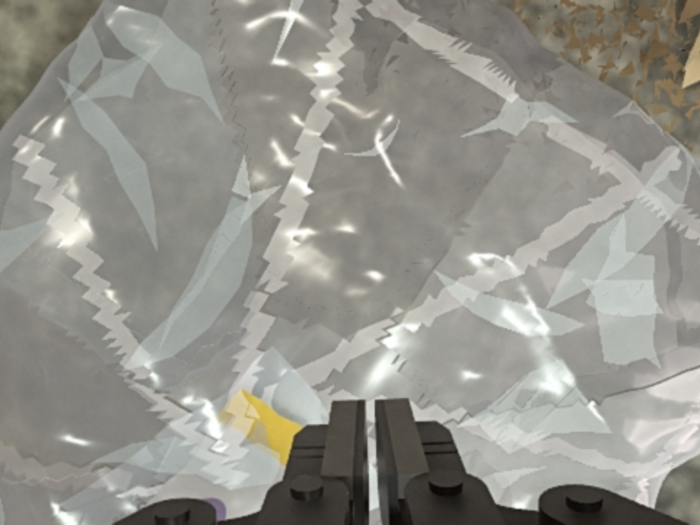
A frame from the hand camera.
Query: what is distance between pixel (318, 477) and pixel (277, 432)
In centimeters, please.
Result: 17.3 centimetres
Query: What is the depth value of pixel (331, 502), in centimeters?
Result: 10.7 centimetres
Query: which is nearer, pixel (318, 477) or pixel (404, 401)
Result: Pixel (318, 477)
Query: Compute the depth of pixel (150, 515) in camera coordinates. In centimeters, please.
Result: 10.6 centimetres
Query: Compute the depth of pixel (337, 502) in camera coordinates. In centimeters, please.
Result: 10.7 centimetres
